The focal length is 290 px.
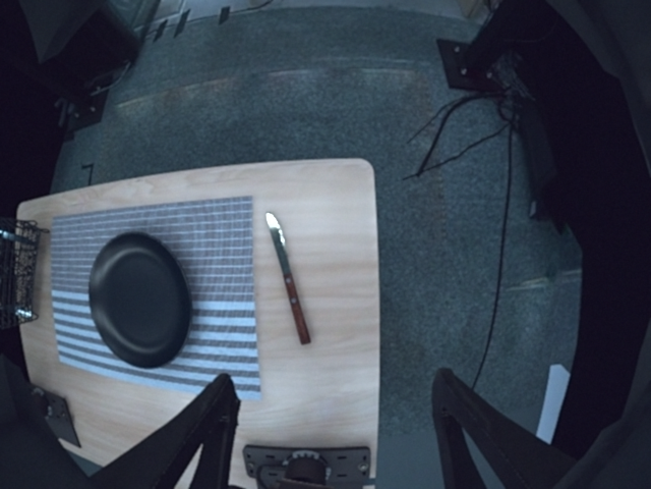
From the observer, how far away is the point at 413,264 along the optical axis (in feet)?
3.45

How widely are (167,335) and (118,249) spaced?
157 mm

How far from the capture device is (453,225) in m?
1.06

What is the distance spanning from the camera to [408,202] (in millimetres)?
1064

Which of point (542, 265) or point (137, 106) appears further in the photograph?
point (137, 106)

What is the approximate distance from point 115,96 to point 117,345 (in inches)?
56.80

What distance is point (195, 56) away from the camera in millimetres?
1119

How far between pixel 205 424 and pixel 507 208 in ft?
4.18

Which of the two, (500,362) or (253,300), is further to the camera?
(500,362)

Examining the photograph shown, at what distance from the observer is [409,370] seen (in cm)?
103.0

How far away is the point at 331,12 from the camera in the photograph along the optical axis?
112.1 centimetres

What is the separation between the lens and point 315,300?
38.8cm

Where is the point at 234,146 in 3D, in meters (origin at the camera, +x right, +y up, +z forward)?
(-0.367, 0.396, 1.087)

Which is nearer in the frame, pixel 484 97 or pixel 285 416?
pixel 285 416

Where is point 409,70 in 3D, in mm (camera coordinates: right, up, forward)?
(373, 770, 1096)

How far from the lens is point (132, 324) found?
1.237ft

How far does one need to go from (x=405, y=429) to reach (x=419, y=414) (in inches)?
3.57
